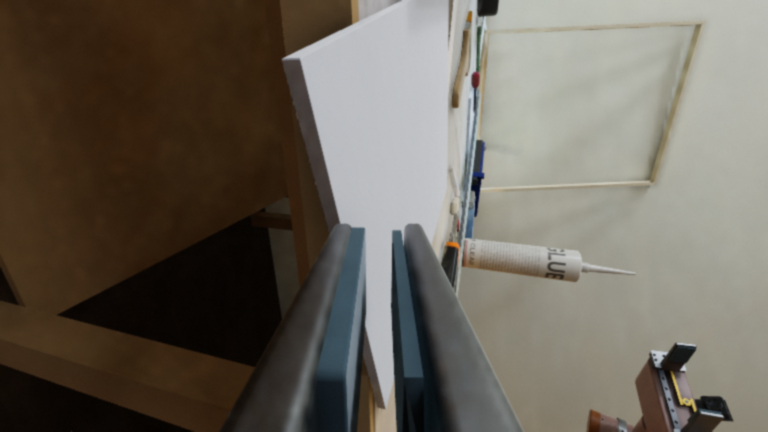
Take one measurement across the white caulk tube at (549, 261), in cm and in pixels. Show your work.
True size ~ 5.4 cm
Edge pixels: (547, 277), (551, 248)
Apparent size = sqrt((551 - 547)**2 + (277 - 248)**2) = 29 px
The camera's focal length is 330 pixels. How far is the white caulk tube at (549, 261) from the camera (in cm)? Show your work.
Depth = focal length * true size / apparent size = 330 * 5.4 / 29 = 61.4 cm
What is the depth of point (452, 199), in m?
0.458
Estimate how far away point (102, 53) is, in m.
0.616
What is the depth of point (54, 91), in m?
0.554
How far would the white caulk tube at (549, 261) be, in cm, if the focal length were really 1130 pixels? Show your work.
Depth = focal length * true size / apparent size = 1130 * 5.4 / 29 = 210.4 cm
